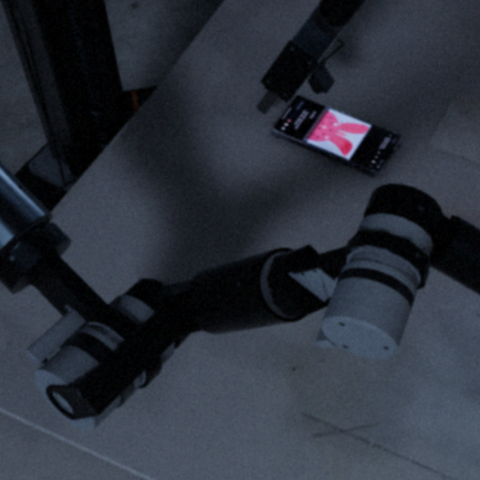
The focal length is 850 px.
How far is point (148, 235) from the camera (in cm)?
108.8
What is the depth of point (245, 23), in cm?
130.9
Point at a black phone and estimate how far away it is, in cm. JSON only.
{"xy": [335, 144], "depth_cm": 115.7}
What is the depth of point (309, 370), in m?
0.985
